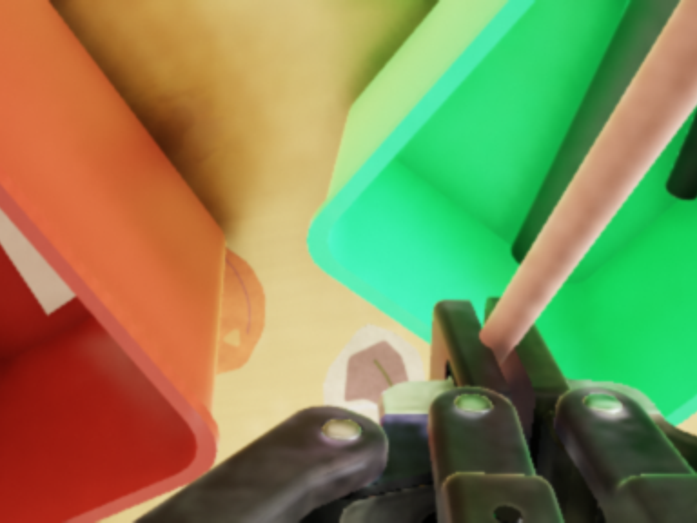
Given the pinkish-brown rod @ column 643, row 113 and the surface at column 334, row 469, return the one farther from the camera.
surface at column 334, row 469
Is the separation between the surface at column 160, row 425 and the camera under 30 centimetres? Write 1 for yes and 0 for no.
1
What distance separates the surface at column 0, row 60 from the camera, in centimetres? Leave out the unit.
20.8
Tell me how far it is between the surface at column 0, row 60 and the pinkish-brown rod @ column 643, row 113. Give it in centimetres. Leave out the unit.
16.8
